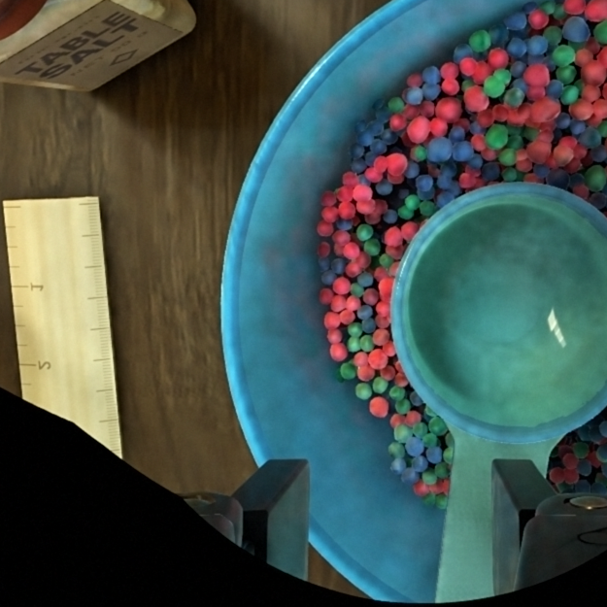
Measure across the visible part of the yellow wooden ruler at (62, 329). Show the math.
Physical size ≈ 3.1 cm
Opposite edges: (16, 334), (111, 325)
Size in pixels = sqrt((111 - 16)^2 + (334 - 325)^2) = 95 px
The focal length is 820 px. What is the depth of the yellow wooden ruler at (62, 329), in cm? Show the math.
Depth = focal length * physical size / size in pixels = 820 * 3.1 / 95 = 26.8 cm
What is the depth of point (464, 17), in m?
0.203
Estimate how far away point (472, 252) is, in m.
0.222
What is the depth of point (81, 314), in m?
0.258
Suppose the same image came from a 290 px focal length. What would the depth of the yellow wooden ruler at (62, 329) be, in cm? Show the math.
Depth = focal length * physical size / size in pixels = 290 * 3.1 / 95 = 9.5 cm
